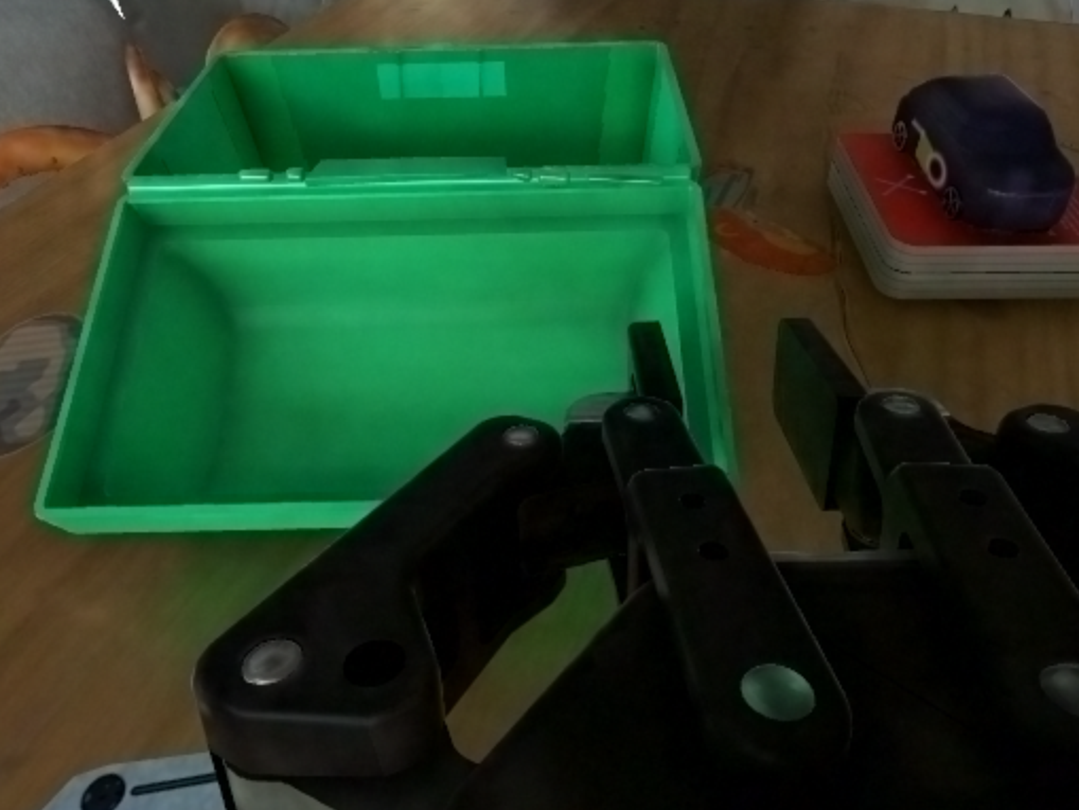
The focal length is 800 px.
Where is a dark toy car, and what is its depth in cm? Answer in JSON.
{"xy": [974, 172], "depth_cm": 23.1}
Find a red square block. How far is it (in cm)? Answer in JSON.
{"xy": [910, 251], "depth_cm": 23.6}
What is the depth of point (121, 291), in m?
0.185
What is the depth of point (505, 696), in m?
0.159
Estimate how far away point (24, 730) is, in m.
0.156
